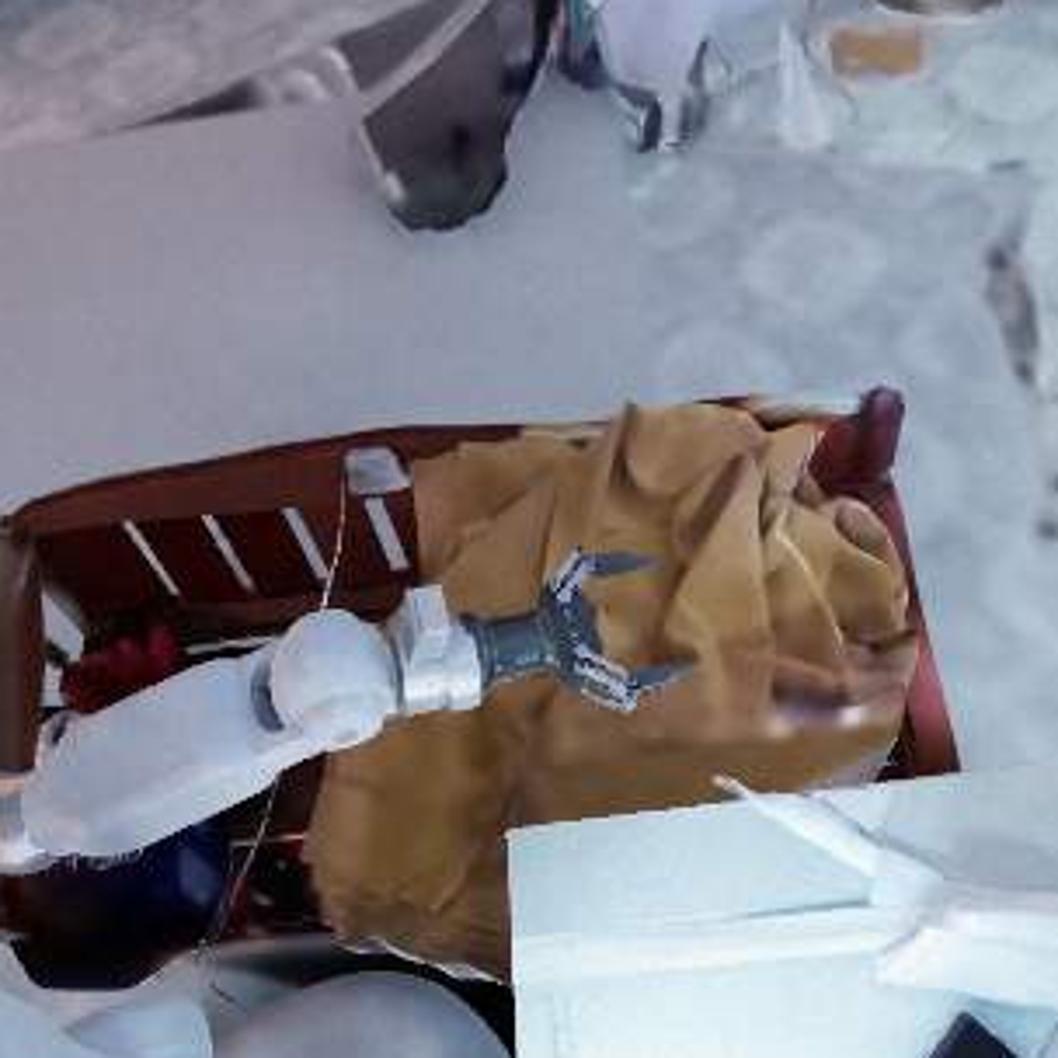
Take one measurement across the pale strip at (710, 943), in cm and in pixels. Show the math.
Actual size: about 35.5 cm
Edges: (512, 961), (911, 925)
Size in the image = sqrt((911 - 512)^2 + (961 - 925)^2) = 401 px
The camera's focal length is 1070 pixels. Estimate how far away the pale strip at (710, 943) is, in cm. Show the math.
Distance = focal length * actual size / size in the image = 1070 * 35.5 / 401 = 94.7 cm
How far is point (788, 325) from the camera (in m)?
2.24
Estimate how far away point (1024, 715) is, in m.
1.73
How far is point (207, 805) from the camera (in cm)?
81.2
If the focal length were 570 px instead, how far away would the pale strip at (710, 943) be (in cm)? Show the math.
Distance = focal length * actual size / size in the image = 570 * 35.5 / 401 = 50.5 cm
